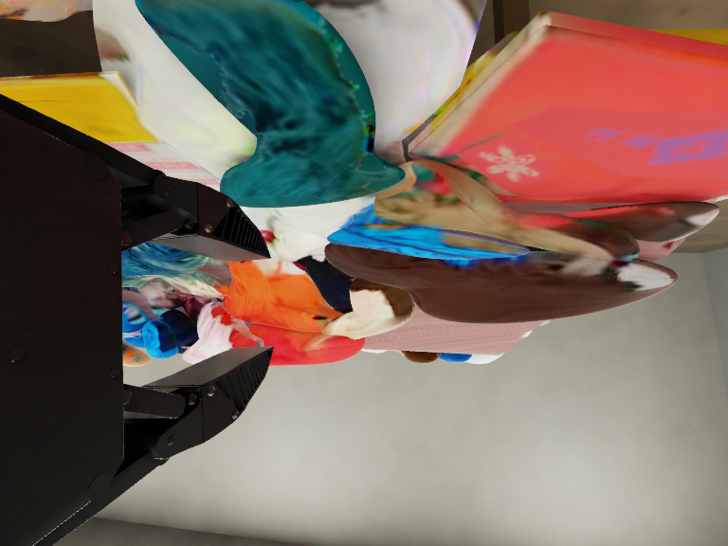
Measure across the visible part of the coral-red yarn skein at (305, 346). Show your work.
Physical span ≈ 7.0 cm
Edges: (303, 364), (307, 331)
Span in the image = √((307 − 303)² + (364 − 331)²) = 33 px
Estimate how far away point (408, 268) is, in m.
0.41
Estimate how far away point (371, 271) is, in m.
0.44
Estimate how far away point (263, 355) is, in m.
0.16
